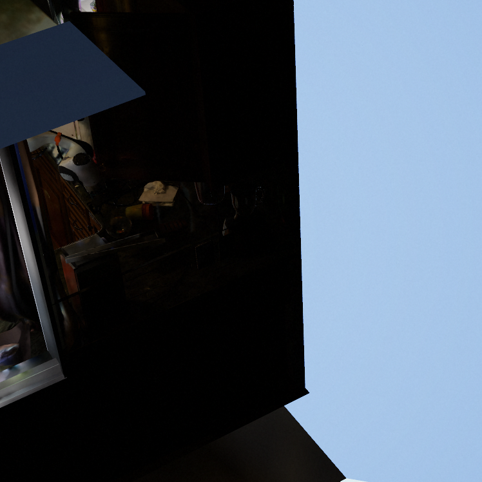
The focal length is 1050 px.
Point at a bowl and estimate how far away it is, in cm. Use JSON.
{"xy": [111, 223], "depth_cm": 478.9}
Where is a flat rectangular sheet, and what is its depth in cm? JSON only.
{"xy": [163, 196], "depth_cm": 496.0}
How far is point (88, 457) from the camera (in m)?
4.679
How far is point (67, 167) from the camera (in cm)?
435.4
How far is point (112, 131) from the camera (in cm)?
409.6
